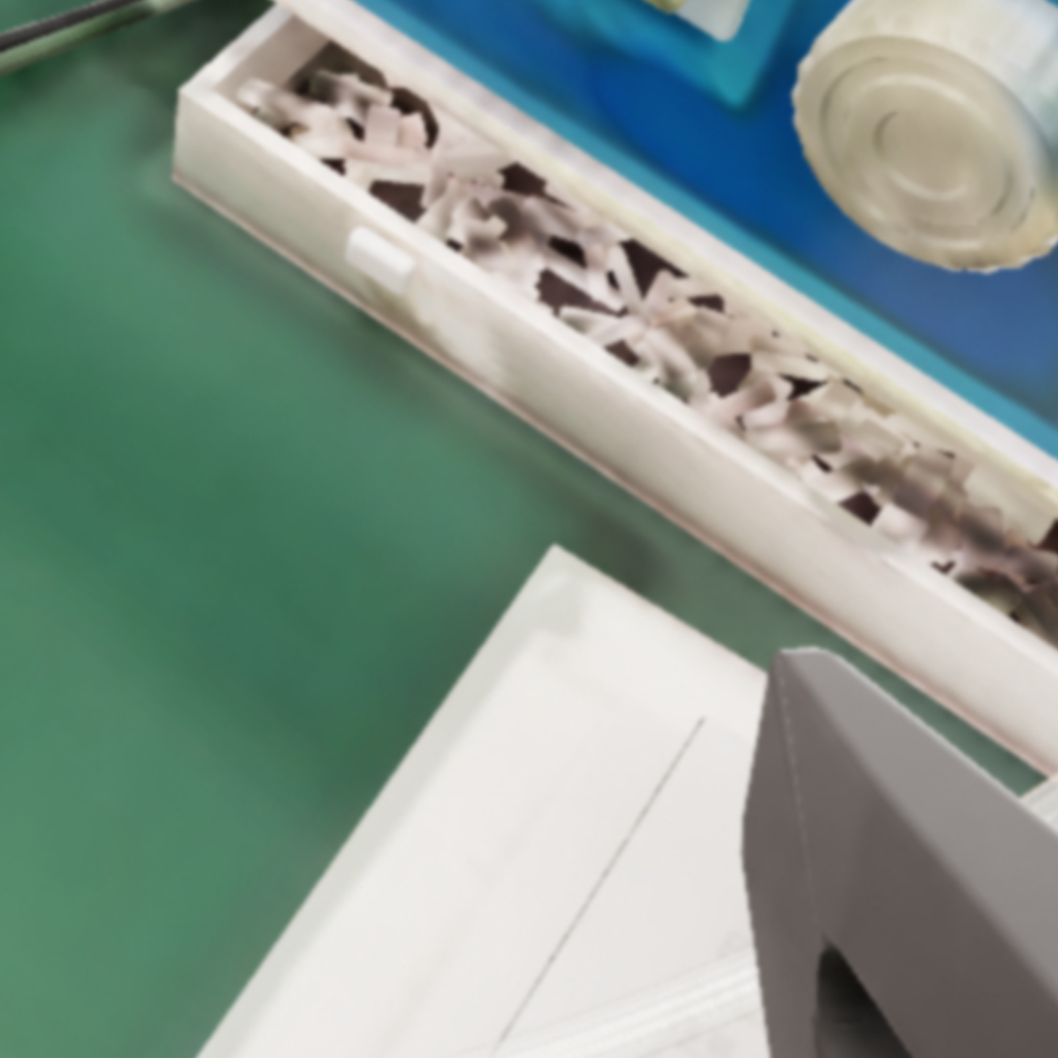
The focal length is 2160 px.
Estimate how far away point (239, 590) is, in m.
0.253
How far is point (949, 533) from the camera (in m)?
0.251
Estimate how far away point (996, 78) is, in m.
0.167
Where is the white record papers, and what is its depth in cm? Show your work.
Pixel: (494, 815)
Opposite edges: (356, 830), (547, 963)
Span in the image = √((547 - 356)² + (963 - 830)²) = 233 px
Actual span ≈ 2.5 cm
Distance from the camera = focal length × actual span / span in the image = 2160 × 2.5 / 233 = 23.2 cm
